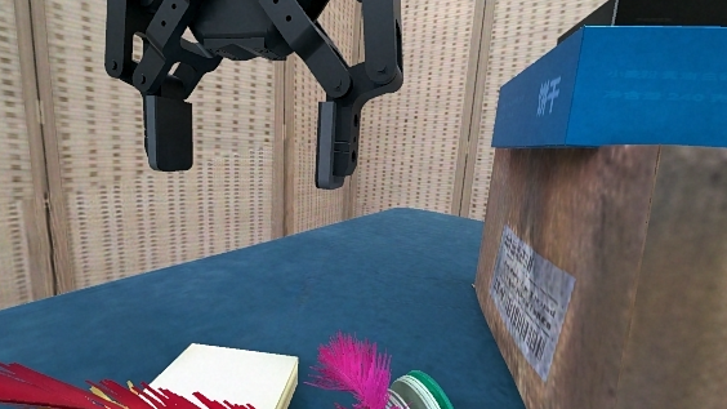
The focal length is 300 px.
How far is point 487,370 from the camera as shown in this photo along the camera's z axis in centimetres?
22.0

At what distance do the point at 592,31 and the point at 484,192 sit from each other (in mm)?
1046

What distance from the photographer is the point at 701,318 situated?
112 mm

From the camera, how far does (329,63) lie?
0.397ft

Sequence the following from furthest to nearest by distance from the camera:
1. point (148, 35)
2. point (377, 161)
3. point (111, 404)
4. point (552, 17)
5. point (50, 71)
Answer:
point (377, 161) → point (552, 17) → point (50, 71) → point (148, 35) → point (111, 404)

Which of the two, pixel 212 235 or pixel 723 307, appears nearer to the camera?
pixel 723 307

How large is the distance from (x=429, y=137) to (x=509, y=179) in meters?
0.96

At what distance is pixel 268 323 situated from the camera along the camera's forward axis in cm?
25.6

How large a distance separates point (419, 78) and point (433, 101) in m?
0.11

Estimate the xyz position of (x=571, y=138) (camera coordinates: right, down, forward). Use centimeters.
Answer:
(9.8, -3.1, 14.2)

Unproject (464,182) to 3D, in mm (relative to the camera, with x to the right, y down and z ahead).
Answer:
(379, -85, 1141)

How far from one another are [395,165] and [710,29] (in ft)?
3.79

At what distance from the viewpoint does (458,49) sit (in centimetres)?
108.5

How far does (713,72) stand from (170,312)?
370 mm

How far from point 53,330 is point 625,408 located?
346 mm

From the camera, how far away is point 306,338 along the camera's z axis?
24.0cm

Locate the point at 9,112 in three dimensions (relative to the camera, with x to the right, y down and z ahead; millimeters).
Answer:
(-673, -175, 566)

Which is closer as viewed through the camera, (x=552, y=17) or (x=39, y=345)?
(x=39, y=345)

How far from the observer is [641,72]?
13.4 cm

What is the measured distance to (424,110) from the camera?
1180mm

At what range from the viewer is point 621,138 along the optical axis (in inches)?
5.49

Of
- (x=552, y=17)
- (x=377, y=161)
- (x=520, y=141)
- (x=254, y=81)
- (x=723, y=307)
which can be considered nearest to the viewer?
(x=723, y=307)
